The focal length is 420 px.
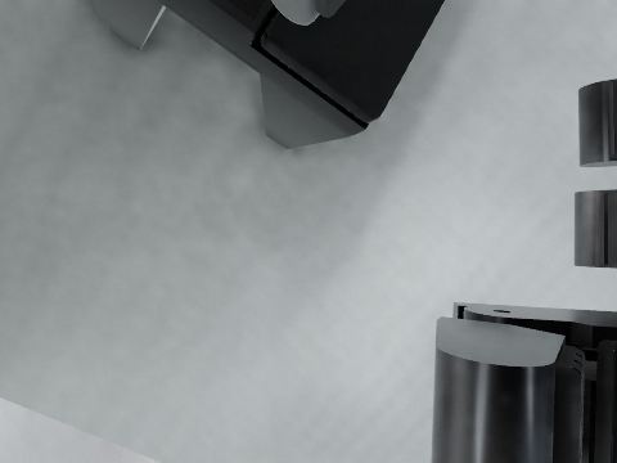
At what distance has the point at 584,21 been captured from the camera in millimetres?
230

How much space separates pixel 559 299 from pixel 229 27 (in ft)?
0.93

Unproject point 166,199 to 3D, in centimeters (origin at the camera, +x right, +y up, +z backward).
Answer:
(-8.2, 1.8, -24.7)

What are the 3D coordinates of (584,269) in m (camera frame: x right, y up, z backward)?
(0.192, -0.026, -0.289)

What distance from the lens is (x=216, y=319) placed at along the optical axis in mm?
278

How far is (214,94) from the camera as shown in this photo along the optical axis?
0.749 feet

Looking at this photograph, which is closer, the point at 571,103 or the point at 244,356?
the point at 571,103

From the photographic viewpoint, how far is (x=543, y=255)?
0.28 metres

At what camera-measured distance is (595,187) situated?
0.27 meters

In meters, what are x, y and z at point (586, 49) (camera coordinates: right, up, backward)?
(0.159, 0.103, -0.236)

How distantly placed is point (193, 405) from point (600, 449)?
0.29 metres

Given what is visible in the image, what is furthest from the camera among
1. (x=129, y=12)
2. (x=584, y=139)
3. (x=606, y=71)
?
(x=606, y=71)

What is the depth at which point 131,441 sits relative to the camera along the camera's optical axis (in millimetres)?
307

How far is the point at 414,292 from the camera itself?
28.3 centimetres

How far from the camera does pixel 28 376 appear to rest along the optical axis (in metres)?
0.28

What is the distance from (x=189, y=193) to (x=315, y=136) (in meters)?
0.10

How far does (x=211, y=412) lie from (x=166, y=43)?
9.52 inches

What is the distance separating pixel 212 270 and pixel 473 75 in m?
0.19

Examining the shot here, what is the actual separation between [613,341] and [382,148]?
19.7 cm

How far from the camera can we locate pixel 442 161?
25.2cm

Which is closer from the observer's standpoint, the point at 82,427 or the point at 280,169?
the point at 280,169

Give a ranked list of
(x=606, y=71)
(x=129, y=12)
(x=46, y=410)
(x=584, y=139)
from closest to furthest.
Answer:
(x=584, y=139) < (x=129, y=12) < (x=606, y=71) < (x=46, y=410)
